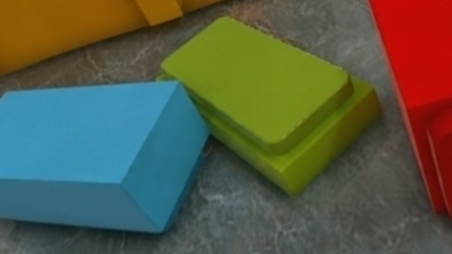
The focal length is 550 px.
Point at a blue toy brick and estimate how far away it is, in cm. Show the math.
Position in the image: (20, 160)
Opposite edges: (66, 224), (79, 87)
Size in pixels = √((79 − 66)² + (224 − 87)²) = 138 px
Physical size ≈ 3.7 cm
Depth = focal length × physical size ÷ size in pixels = 550 × 3.7 ÷ 138 = 14.7 cm
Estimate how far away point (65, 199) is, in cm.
13.1
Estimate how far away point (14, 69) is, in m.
0.230
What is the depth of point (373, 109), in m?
0.134
